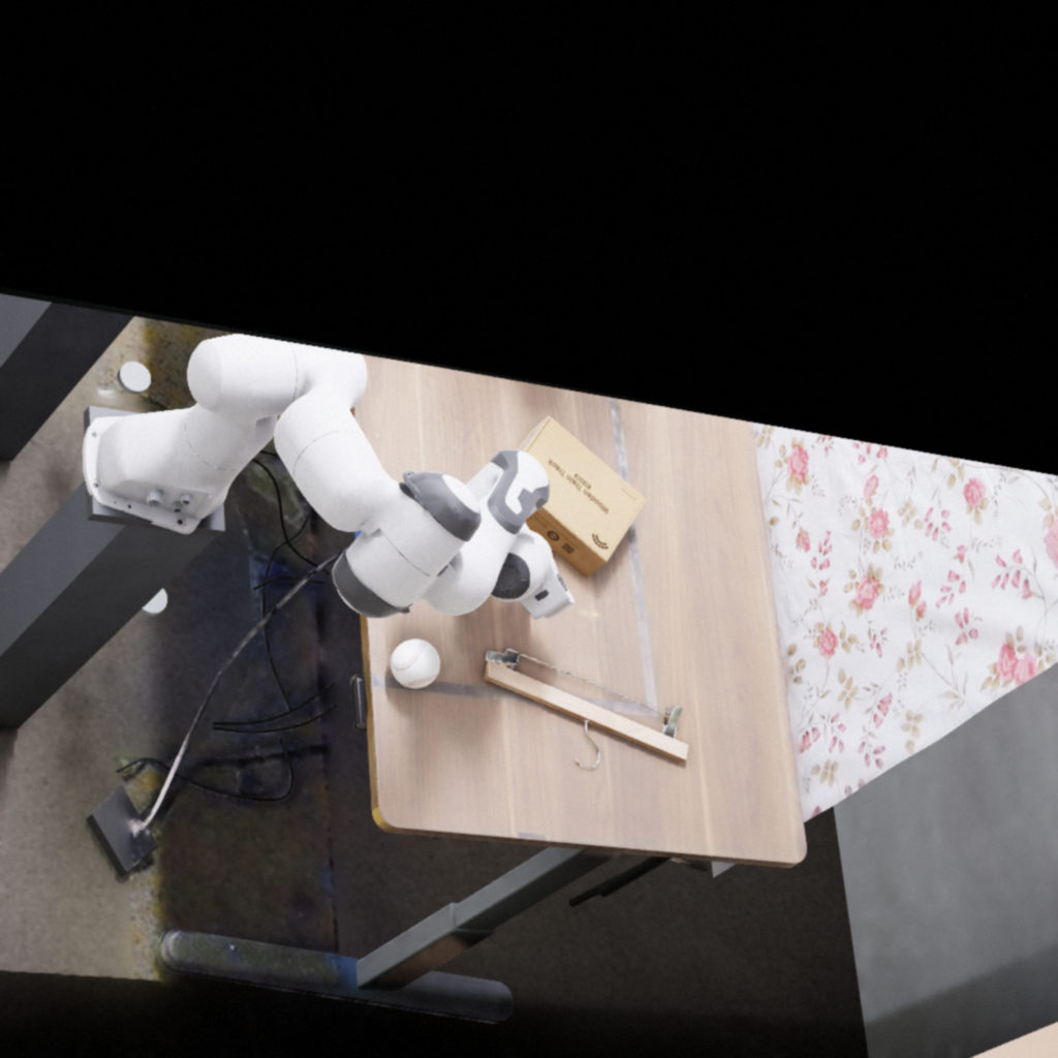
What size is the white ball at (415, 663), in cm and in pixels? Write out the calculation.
Physical size: about 7.2 cm
Endpoints: (390, 663), (439, 663)
Apparent size = 439 - 390 = 49 px
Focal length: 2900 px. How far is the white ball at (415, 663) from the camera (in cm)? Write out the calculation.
Distance = focal length * physical size / apparent size = 2900 * 7.2 / 49 = 426.1 cm
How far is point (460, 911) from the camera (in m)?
4.707
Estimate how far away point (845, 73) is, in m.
2.880
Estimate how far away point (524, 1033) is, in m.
5.153
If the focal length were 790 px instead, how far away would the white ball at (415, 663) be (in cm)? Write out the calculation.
Distance = focal length * physical size / apparent size = 790 * 7.2 / 49 = 116.1 cm
